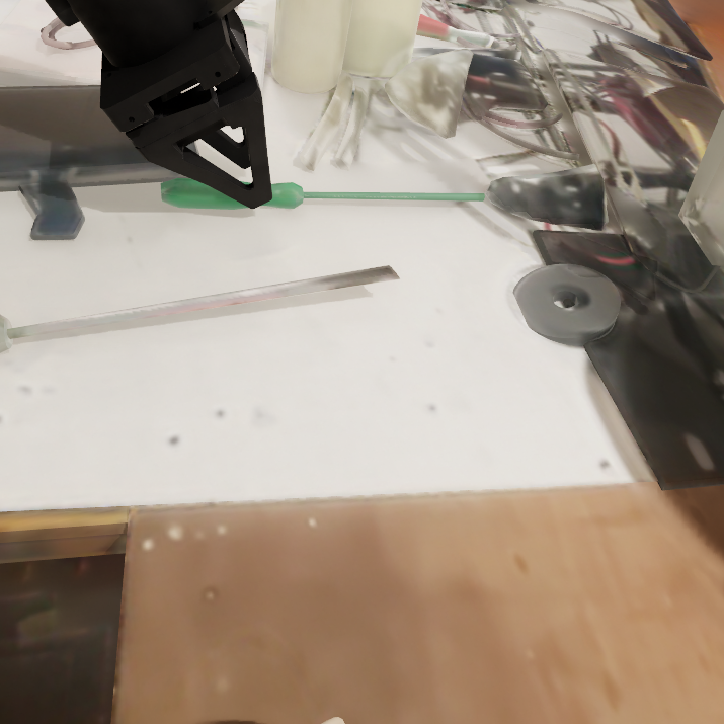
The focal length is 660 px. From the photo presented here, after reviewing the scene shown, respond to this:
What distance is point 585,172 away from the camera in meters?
0.46

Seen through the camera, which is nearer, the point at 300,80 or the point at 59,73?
the point at 59,73

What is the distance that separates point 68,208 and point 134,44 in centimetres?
10.6

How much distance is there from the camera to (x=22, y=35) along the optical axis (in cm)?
47.9

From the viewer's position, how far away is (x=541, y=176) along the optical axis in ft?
1.50

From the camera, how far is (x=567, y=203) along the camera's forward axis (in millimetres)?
451

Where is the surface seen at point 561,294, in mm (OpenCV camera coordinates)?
(120, -41, 392)

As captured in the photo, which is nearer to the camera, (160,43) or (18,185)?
(160,43)

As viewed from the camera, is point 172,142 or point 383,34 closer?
point 172,142

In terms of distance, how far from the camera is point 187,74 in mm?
291

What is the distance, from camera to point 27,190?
1.214 ft

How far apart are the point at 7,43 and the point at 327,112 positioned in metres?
0.23

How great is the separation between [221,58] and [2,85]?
246 millimetres

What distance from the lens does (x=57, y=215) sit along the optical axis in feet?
1.18

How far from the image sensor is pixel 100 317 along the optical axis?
1.006 feet

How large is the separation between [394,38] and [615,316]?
31.1 cm

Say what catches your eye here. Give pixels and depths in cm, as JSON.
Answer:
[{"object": "green screwdriver", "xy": [290, 193], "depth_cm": 39.8}, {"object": "grey ring", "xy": [599, 312], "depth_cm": 37.5}]

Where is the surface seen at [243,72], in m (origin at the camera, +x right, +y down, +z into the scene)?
(-0.057, -0.140, 0.319)
